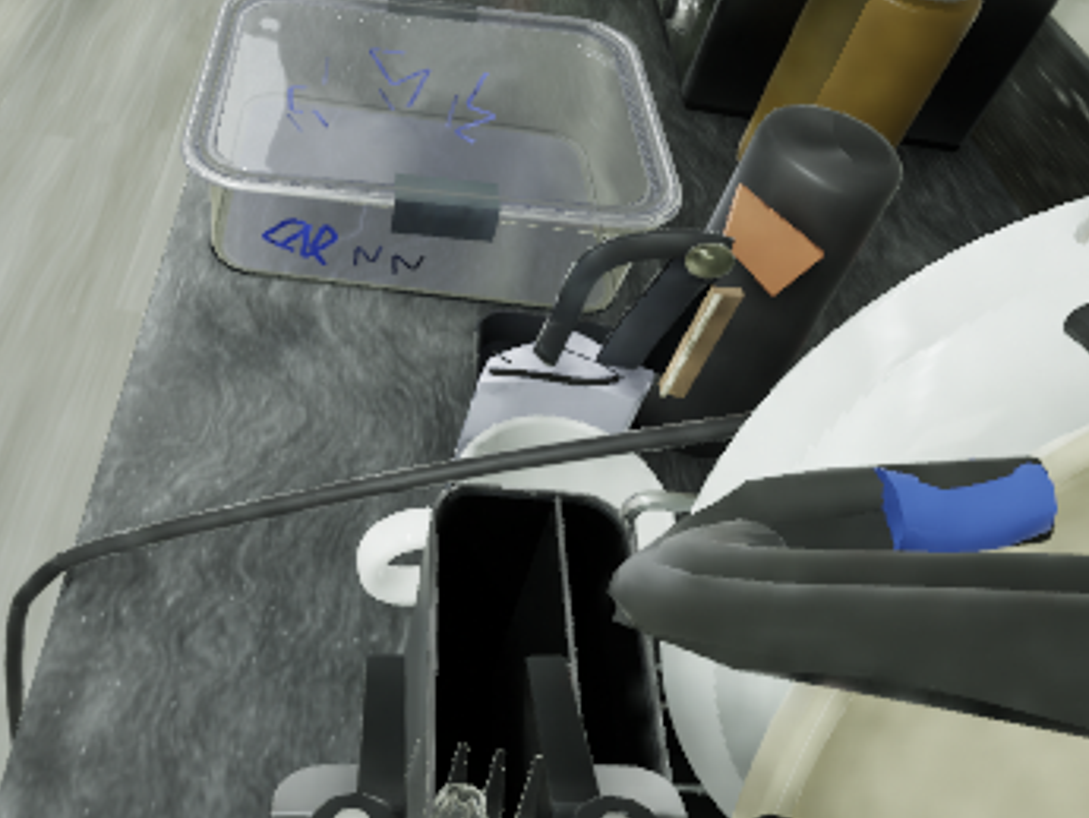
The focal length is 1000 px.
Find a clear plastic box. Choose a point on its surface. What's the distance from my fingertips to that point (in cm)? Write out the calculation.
Where the fingertips would meet: at (465, 704), depth ≈ 17.6 cm
Clear plastic box: at (430, 127), depth ≈ 55.7 cm
Forward = object depth - fingertip depth = 55.7 - 17.6 = 38.1 cm
Right of the fingertips ≈ 0.3 cm
Down from the fingertips ≈ -15.3 cm
Straight-line distance = sqrt(forward^2 + right^2 + down^2) = sqrt(38.1^2 + 0.3^2 + (-15.3)^2) = 41.1 cm
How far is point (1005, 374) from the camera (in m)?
0.209
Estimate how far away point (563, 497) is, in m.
0.285
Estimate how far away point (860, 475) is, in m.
0.105
